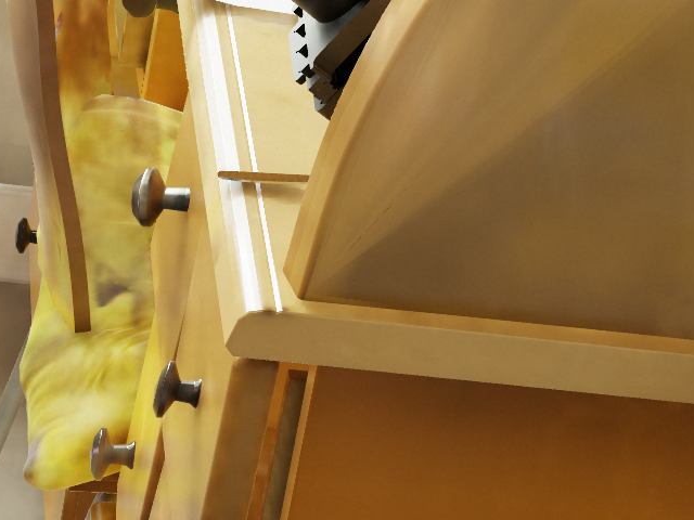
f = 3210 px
**From the camera's point of view, is pixel (477,157) or pixel (155,24) farther away? Return JSON.**
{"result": "pixel (155,24)"}

**For this image, determine the depth of pixel (548,417). (in feet) Return JSON.**
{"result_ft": 4.6}

**Compute the depth of pixel (622,468) in camera coordinates. (in feet) Return JSON.**
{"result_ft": 4.7}

